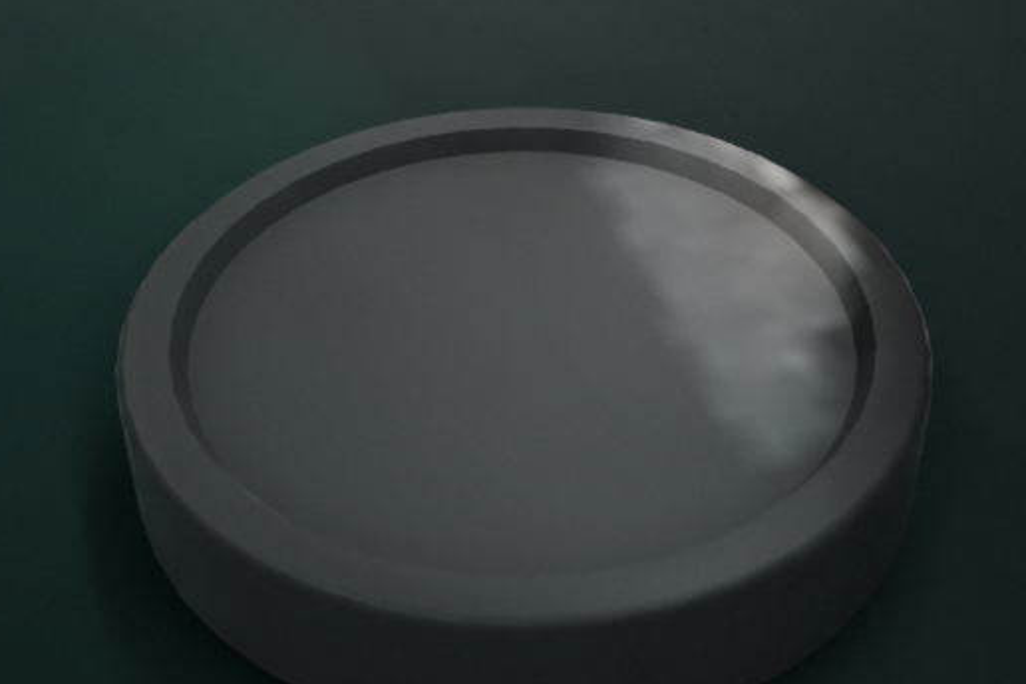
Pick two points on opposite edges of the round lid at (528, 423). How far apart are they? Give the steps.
Real size: about 9.6 cm
Edges: (121, 423), (926, 423)
Size in pixels = 926 - 121 = 805 px
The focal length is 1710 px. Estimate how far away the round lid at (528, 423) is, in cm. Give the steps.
Depth = focal length * real size / size in pixels = 1710 * 9.6 / 805 = 20.4 cm
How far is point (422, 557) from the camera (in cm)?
19.2
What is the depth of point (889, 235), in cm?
26.3
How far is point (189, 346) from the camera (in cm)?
22.4
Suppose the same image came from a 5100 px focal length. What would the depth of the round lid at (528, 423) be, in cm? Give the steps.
Depth = focal length * real size / size in pixels = 5100 * 9.6 / 805 = 60.8 cm
